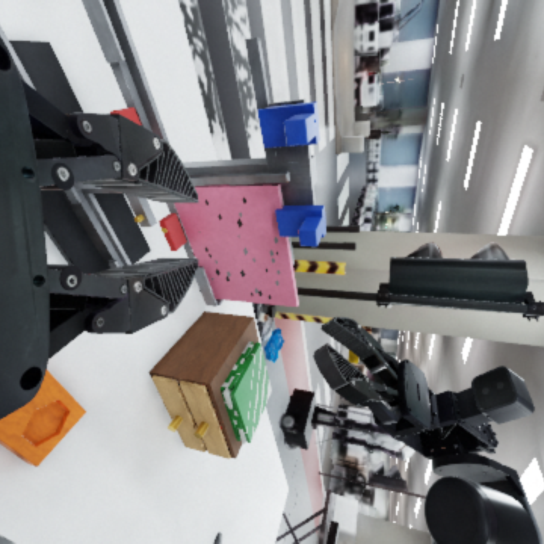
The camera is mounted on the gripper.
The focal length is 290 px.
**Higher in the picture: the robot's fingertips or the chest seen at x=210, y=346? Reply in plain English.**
The robot's fingertips are higher in the picture.

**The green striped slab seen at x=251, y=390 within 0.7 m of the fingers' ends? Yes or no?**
Yes

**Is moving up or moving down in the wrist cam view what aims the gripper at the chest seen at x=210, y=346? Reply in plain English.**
Move the hand down.

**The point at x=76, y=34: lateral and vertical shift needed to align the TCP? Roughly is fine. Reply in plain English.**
Correction is 0.21 m to the left and 0.24 m up.

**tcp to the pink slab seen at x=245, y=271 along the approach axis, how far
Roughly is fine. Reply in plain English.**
Something like 0.14 m.

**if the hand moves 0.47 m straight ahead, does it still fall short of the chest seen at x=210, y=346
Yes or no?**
No

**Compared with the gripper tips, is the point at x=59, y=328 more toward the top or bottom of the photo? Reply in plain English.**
The point at x=59, y=328 is nearer the bottom of the photo than the gripper tips.

